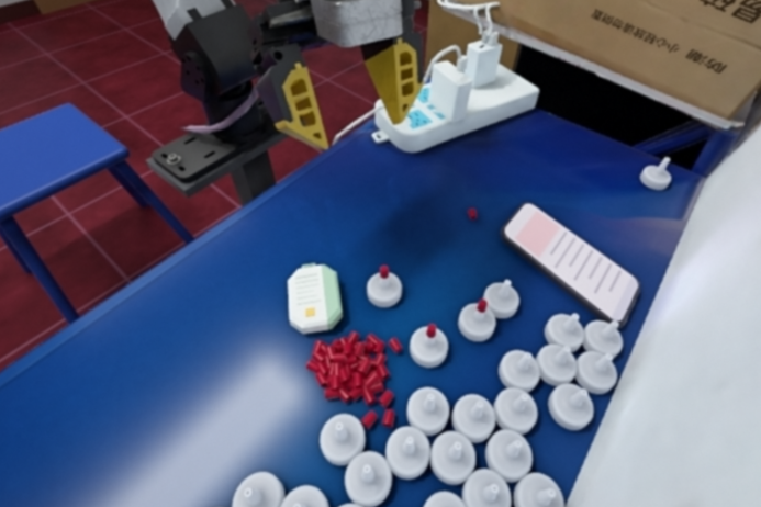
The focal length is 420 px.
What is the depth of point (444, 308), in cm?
39.5
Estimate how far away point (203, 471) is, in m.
0.299
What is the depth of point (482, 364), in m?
0.360
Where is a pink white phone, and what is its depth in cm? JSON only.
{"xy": [532, 240], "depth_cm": 44.2}
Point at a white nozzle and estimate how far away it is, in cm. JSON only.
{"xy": [597, 330], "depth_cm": 37.2}
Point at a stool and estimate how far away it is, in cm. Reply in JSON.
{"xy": [33, 168], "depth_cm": 94.9}
